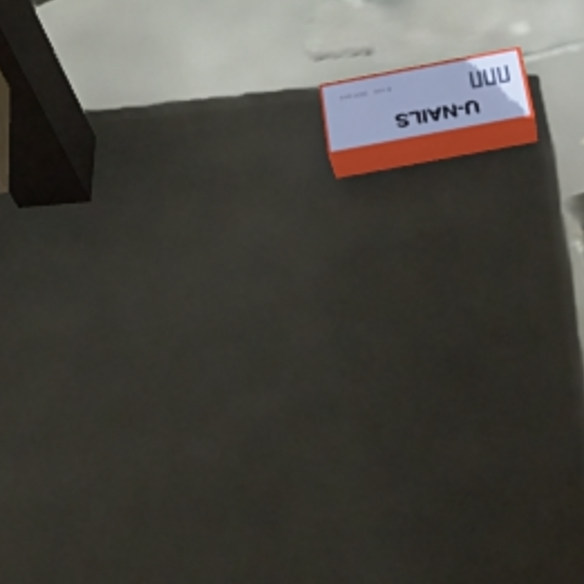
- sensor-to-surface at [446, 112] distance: 80.1 centimetres
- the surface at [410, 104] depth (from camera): 80.7 centimetres
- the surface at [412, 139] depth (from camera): 79.8 centimetres
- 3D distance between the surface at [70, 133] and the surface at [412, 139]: 17.3 centimetres
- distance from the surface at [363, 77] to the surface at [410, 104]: 3.0 centimetres
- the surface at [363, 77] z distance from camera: 81.9 centimetres
